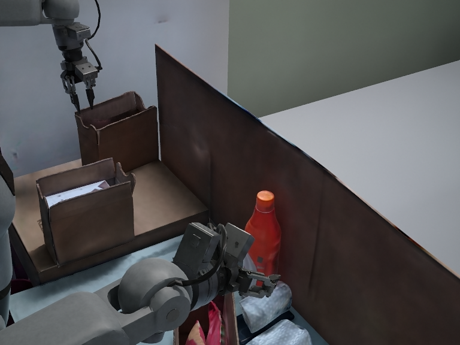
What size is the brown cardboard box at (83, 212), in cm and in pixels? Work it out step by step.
Actual span ≈ 23.5 cm
Endpoints: (41, 224), (132, 199)
Span in pixels = sqrt((132 - 41)^2 + (224 - 199)^2) = 94 px
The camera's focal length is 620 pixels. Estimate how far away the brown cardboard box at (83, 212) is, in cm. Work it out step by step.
Depth = focal length * actual span / span in pixels = 620 * 23.5 / 94 = 155.0 cm
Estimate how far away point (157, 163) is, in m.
1.959
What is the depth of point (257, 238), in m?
1.407
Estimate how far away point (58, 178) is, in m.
1.557
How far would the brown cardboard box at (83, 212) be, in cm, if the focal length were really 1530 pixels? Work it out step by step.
Depth = focal length * actual span / span in pixels = 1530 * 23.5 / 94 = 382.5 cm
